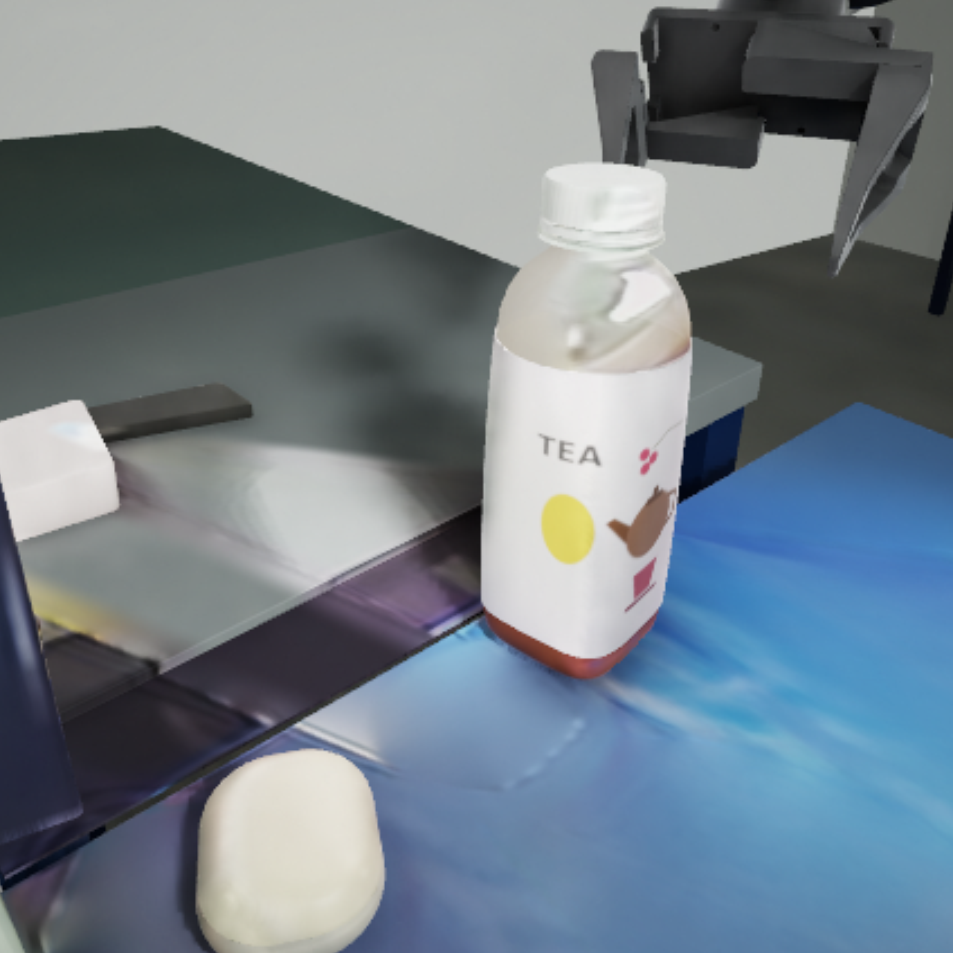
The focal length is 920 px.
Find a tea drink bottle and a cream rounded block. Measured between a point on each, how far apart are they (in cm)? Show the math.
Tea drink bottle: at (542, 576), depth ≈ 32.1 cm
Cream rounded block: at (297, 877), depth ≈ 23.8 cm
Offset across the image ≈ 9.3 cm
Depth offset = 32.1 − 23.8 = 8.3 cm
Distance = √(offset across the image² + depth offset²) = √(9.3² + 8.3²) = 12.5 cm
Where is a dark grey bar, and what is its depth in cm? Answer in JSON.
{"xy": [194, 405], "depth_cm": 52.1}
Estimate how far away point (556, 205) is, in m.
0.281
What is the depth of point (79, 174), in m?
1.104
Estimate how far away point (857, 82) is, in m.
0.368
